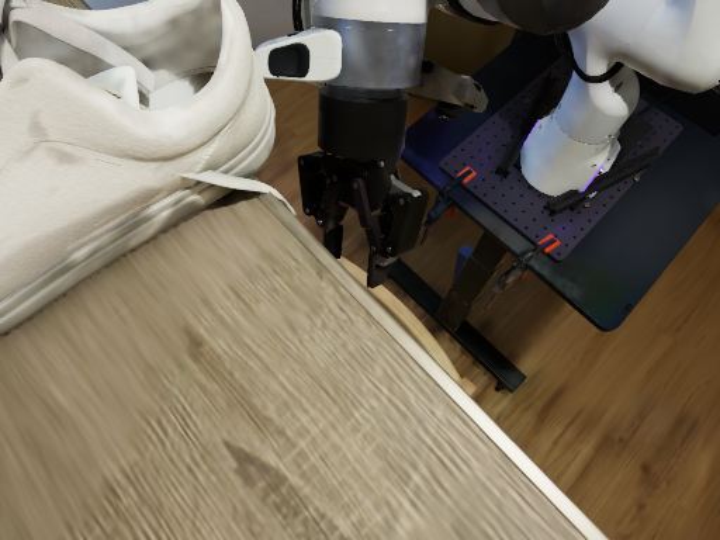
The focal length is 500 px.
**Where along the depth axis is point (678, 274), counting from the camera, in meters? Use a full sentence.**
The z-distance from the camera to point (678, 274) is 1.84 m.

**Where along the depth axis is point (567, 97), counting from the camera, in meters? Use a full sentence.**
The z-distance from the camera to point (567, 97) is 0.84 m.

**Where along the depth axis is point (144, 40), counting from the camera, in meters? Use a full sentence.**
The z-distance from the camera to point (144, 40) is 0.27 m.

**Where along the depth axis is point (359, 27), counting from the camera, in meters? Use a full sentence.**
The z-distance from the camera to point (359, 27) is 0.35 m.

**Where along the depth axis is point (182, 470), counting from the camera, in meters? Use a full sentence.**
The z-distance from the camera to point (182, 470) is 0.25 m.

